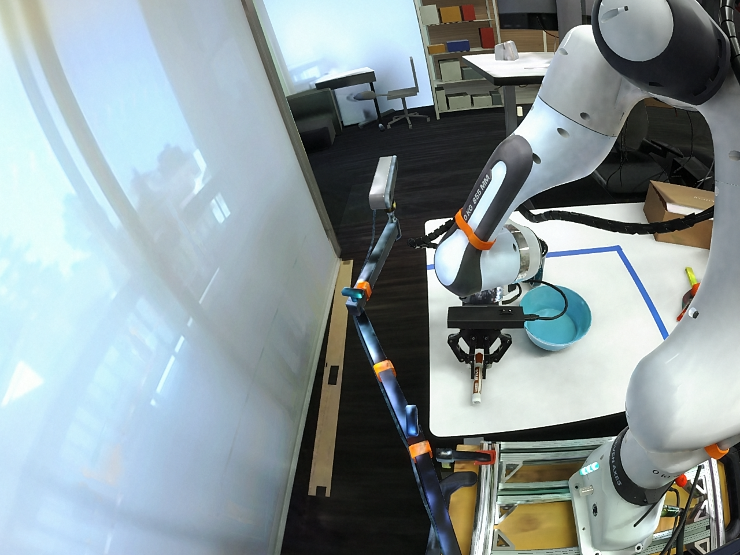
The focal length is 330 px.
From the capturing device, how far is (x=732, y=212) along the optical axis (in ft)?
0.470

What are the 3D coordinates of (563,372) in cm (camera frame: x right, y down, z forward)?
(42.5, 20.8, 62.5)

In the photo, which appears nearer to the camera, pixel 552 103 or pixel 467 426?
pixel 552 103

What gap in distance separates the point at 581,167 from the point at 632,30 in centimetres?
19.2

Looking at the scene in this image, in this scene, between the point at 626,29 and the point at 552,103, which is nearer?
the point at 626,29

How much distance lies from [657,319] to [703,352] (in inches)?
26.01

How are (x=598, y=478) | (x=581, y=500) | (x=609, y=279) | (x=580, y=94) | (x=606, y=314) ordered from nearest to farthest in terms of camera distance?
(x=580, y=94) < (x=598, y=478) < (x=581, y=500) < (x=606, y=314) < (x=609, y=279)

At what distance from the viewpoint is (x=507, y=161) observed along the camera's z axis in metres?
0.341

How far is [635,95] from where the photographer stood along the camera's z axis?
0.223 m

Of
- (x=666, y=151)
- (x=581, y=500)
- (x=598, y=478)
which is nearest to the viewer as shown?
(x=598, y=478)

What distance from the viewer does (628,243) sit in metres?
0.836

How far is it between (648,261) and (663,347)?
2.671 feet

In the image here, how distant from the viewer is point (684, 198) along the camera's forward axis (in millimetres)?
717

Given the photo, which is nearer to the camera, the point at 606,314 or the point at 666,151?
the point at 606,314

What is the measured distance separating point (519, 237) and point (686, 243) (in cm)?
86.9

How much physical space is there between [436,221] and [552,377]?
0.678m

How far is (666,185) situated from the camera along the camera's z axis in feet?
2.626

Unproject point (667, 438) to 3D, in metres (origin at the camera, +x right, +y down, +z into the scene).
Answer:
(0.243, 0.131, 0.172)

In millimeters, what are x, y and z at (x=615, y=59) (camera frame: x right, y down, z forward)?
(189, -168, 168)

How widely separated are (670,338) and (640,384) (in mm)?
51

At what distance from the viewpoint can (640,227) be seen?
242mm

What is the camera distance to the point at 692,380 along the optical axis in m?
0.166

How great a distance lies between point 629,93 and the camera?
0.731ft
